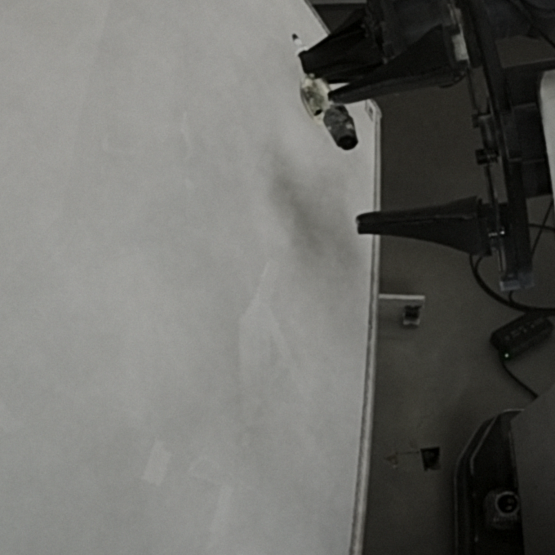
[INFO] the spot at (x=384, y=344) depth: 52 inches
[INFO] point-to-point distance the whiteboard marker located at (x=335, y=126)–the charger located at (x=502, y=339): 41 inches
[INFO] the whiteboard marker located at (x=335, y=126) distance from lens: 15 inches
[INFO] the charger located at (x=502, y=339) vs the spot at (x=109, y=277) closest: the spot at (x=109, y=277)
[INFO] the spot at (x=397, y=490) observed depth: 39 inches
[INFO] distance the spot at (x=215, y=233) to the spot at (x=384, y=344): 42 inches
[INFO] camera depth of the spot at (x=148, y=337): 10 inches
